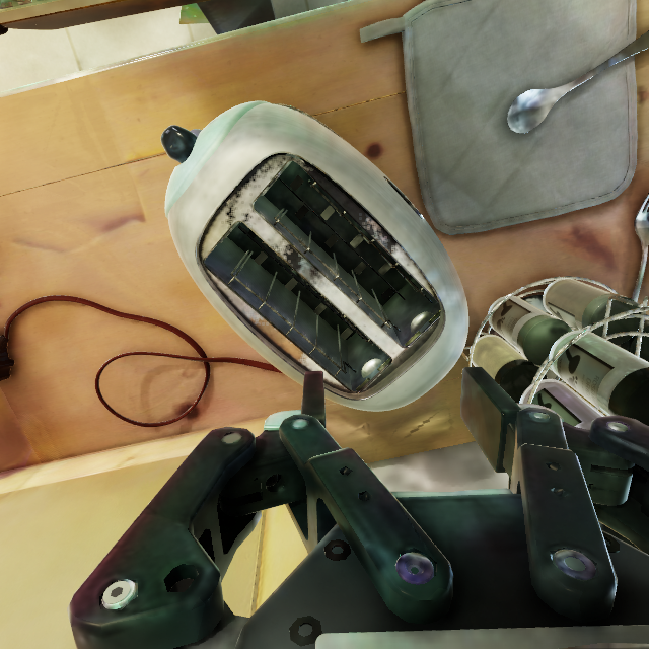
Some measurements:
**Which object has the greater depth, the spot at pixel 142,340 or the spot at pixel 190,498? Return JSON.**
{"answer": "spot at pixel 142,340"}

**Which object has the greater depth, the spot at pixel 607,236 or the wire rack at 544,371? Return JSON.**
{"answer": "spot at pixel 607,236"}

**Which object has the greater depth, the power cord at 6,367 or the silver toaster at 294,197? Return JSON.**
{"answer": "power cord"}

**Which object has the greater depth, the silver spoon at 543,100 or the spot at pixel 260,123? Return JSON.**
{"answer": "silver spoon at 543,100"}

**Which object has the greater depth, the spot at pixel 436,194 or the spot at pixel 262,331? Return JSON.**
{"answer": "spot at pixel 436,194"}

